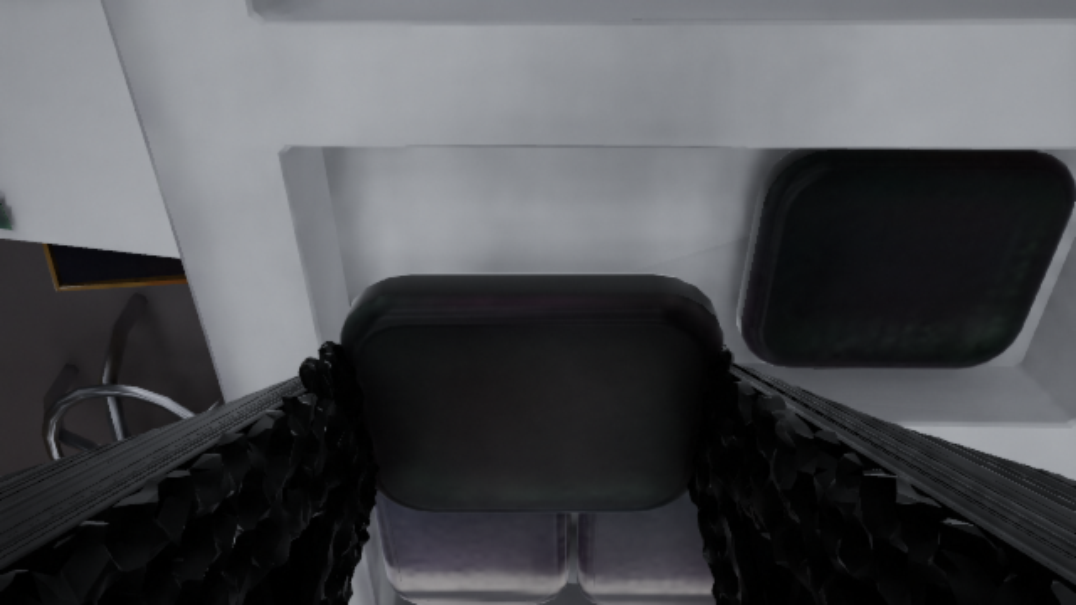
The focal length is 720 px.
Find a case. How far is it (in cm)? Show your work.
Position in the image: (515, 373)
Edges: (363, 393), (702, 393)
Apparent size = 702 - 363 = 339 px
Real size ≈ 4.1 cm
Depth = focal length * real size / apparent size = 720 * 4.1 / 339 = 8.7 cm
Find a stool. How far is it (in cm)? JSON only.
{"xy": [111, 399], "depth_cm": 98.1}
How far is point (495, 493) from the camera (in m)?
0.097
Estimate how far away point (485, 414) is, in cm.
8.8
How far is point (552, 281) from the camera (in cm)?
8.2
